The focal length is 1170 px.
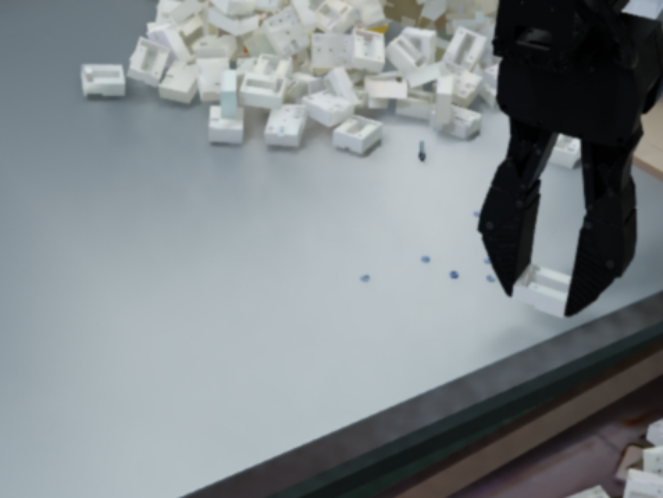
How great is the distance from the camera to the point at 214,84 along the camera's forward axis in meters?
0.984

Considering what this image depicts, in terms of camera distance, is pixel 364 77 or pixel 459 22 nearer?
pixel 364 77

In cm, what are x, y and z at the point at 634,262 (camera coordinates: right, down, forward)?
(21.7, 0.9, 83.4)

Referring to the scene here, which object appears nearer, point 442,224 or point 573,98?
point 573,98

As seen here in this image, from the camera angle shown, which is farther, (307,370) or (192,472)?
(307,370)

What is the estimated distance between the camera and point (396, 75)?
1.021 m

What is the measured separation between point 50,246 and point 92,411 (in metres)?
0.177

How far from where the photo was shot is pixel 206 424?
2.249ft

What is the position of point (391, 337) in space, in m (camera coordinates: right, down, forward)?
(0.039, 0.057, 0.757)

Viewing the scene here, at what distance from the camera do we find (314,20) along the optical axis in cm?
99.8

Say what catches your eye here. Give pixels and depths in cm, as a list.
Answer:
- white block (548, 285): 74.3 cm

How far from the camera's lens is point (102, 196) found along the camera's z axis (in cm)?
88.4

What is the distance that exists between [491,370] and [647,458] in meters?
0.139

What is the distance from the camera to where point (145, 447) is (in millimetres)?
669

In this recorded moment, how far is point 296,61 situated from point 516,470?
16.39 inches

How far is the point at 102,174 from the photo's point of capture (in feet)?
2.986

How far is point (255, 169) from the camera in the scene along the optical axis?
3.030 ft

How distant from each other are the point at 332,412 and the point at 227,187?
263mm
